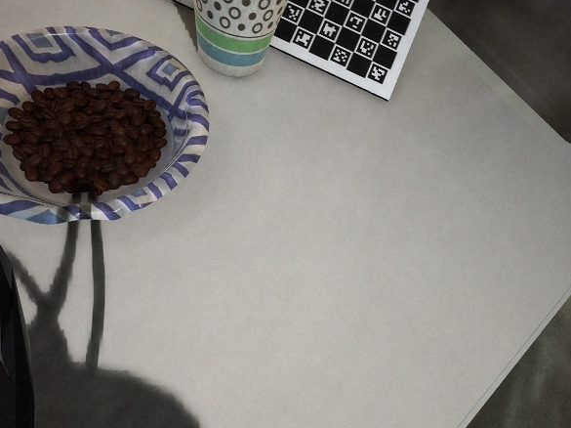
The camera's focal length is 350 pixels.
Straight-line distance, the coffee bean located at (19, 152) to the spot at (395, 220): twenty-six centimetres.
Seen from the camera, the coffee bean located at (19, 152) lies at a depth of twenty-one centimetres.
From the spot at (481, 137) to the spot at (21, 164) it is thirty-nine centimetres.
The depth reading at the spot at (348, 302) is twenty-four centimetres.
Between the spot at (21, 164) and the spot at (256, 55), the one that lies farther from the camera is the spot at (256, 55).
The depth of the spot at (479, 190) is thirty-two centimetres.
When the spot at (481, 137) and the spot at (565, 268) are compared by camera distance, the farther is the spot at (481, 137).
